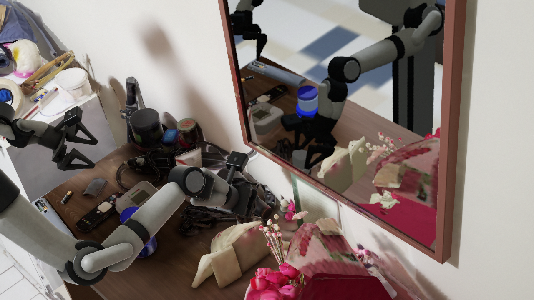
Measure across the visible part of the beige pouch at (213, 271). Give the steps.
Physical size ≈ 11.0 cm
Edges: (194, 278), (238, 262)
Size in the image = √((238 - 194)² + (278 - 262)²) = 47 px
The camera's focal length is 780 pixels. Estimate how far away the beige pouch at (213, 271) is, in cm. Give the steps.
Depth = focal length × physical size / size in the image = 780 × 11.0 / 47 = 182.6 cm
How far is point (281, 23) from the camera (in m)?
1.547
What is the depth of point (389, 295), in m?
1.603
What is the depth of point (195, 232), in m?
1.993
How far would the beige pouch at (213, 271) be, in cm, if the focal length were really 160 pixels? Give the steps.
Depth = focal length × physical size / size in the image = 160 × 11.0 / 47 = 37.4 cm
